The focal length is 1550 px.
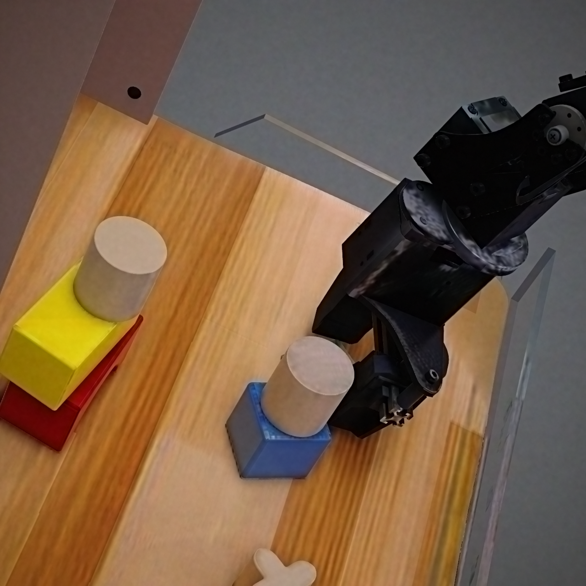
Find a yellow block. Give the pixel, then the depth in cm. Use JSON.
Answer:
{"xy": [65, 357], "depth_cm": 56.8}

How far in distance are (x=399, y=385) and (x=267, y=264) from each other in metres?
0.124

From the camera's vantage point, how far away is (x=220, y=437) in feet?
2.127

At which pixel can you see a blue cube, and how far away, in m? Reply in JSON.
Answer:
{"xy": [266, 457], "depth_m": 0.629}

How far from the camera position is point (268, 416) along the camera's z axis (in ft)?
2.043

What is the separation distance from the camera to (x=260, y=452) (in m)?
0.625

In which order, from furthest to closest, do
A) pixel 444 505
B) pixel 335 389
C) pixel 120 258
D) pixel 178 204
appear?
pixel 178 204 → pixel 444 505 → pixel 335 389 → pixel 120 258

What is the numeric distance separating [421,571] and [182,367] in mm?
132

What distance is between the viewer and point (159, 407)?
2.120 ft

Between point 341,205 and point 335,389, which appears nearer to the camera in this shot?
point 335,389

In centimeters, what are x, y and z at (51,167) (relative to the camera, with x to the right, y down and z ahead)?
(-11.1, -5.8, 71.2)

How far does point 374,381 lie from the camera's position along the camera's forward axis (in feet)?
2.045

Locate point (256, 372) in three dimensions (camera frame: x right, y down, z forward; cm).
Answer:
(-1.6, 3.5, 67.9)

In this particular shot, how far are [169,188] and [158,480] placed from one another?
167 mm

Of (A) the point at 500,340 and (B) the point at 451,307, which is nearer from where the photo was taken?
(B) the point at 451,307

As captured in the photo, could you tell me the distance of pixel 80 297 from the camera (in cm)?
58.5

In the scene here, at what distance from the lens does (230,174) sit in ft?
2.476

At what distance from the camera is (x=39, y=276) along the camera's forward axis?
0.667m

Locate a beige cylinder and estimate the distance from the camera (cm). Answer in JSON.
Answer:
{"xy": [304, 399], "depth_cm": 60.7}

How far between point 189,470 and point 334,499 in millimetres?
64

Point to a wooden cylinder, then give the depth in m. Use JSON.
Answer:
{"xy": [122, 283], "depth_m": 0.570}
